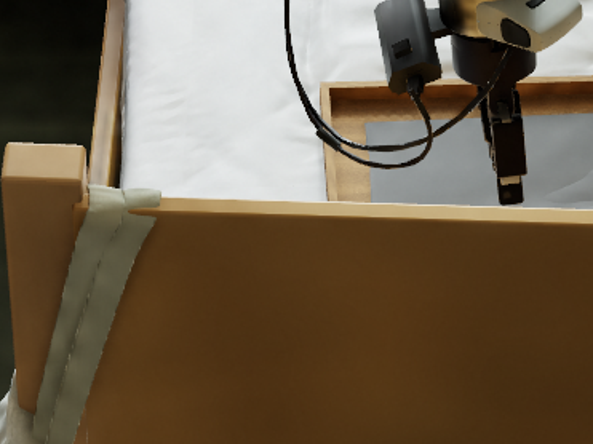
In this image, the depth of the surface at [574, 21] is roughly 2.58 metres.
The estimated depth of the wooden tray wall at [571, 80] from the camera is 2.89 metres.
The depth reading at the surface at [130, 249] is 2.36 metres.
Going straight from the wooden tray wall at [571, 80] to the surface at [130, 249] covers 0.68 metres.
